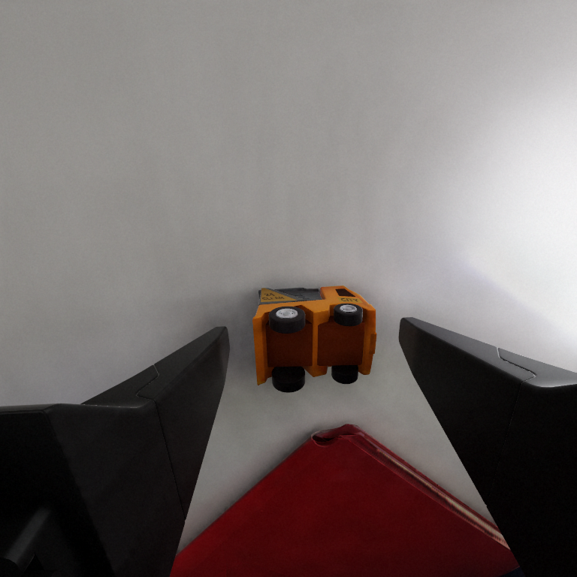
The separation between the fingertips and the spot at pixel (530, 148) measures ten centimetres.
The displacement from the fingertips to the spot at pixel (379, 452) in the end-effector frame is four centimetres to the right, eight centimetres down and two centimetres forward.
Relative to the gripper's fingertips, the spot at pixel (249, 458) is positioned three centimetres to the left, nine centimetres down and two centimetres forward.
